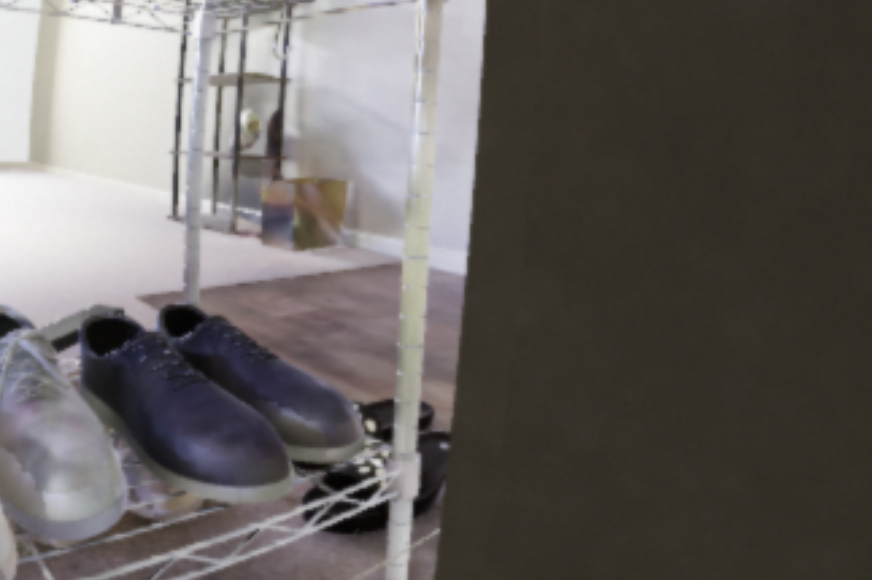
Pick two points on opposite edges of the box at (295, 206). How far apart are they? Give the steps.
Actual span ≈ 34.6 cm
Opposite edges: (262, 202), (344, 213)
Apparent span = √((344 - 262)² + (213 - 202)²) = 83 px
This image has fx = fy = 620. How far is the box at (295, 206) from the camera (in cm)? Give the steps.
Distance from the camera = focal length × actual span / apparent span = 620 × 34.6 / 83 = 258.5 cm
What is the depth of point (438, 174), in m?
2.302
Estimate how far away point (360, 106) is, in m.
2.567
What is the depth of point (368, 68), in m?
2.533
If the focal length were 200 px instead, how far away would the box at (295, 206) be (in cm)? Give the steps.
Distance from the camera = focal length × actual span / apparent span = 200 × 34.6 / 83 = 83.4 cm
